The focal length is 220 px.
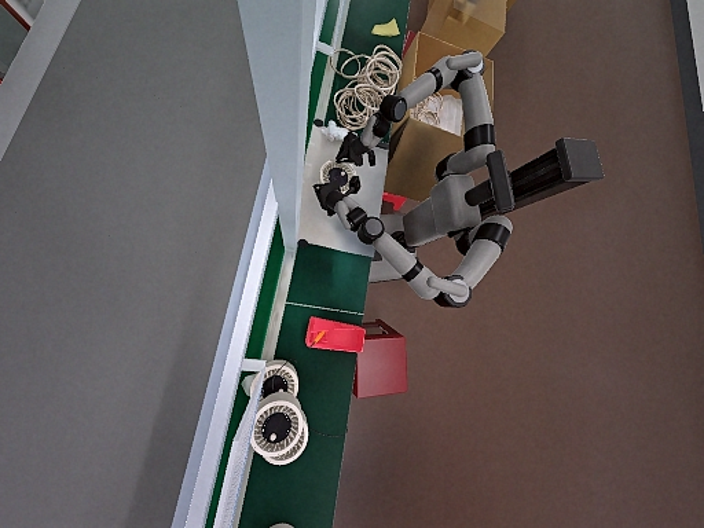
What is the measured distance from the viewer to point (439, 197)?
0.80 metres

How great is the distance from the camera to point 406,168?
1090 mm

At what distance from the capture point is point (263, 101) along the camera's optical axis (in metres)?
0.18

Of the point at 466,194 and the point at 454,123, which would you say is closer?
the point at 466,194

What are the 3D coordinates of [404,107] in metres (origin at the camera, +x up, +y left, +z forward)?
(0.463, -0.157, 0.644)

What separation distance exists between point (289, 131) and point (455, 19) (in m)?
2.19

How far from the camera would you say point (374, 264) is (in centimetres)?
147.6

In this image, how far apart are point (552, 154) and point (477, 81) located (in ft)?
1.04

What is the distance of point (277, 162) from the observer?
26.4 cm

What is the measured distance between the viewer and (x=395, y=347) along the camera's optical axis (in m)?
1.16

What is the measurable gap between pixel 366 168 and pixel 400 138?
20.8cm

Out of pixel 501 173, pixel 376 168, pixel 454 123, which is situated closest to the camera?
pixel 501 173

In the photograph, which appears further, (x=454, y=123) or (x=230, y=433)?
(x=454, y=123)

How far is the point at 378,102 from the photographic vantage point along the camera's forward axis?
0.96 m

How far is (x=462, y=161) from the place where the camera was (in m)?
0.73

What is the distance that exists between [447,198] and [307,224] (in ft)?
1.70

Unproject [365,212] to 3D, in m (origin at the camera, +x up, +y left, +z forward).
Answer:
(0.145, -0.037, 0.609)

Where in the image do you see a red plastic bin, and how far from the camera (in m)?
[344, 334], 0.816 m

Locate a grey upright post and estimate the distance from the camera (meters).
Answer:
(277, 25), 0.127 meters
